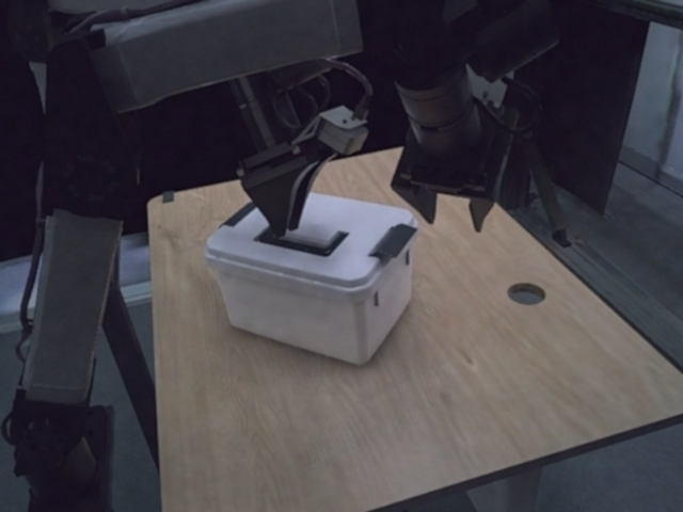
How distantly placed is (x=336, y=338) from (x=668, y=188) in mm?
1979

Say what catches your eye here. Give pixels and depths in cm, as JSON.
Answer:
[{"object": "white box lid", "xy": [336, 230], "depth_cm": 78.8}]

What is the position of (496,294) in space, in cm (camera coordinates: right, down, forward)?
(21.9, 5.5, 87.9)

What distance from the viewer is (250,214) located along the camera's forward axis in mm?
842

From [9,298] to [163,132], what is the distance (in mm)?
745

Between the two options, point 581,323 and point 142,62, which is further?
point 581,323

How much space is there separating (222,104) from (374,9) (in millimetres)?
1731

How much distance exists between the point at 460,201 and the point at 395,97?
1097mm

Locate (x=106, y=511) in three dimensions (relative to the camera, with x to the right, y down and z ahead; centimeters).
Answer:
(-23.5, 25.5, 62.1)

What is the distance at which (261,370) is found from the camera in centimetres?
79.3

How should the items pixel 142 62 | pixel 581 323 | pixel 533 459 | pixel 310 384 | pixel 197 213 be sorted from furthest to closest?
1. pixel 197 213
2. pixel 581 323
3. pixel 310 384
4. pixel 533 459
5. pixel 142 62

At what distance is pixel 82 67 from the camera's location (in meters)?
0.40

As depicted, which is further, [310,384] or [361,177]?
[361,177]

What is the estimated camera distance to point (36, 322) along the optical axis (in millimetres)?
518

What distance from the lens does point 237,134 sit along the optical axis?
6.965 feet

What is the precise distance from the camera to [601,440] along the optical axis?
26.09 inches

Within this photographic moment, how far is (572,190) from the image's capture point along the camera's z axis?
7.413 ft

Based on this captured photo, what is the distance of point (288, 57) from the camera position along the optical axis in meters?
0.44
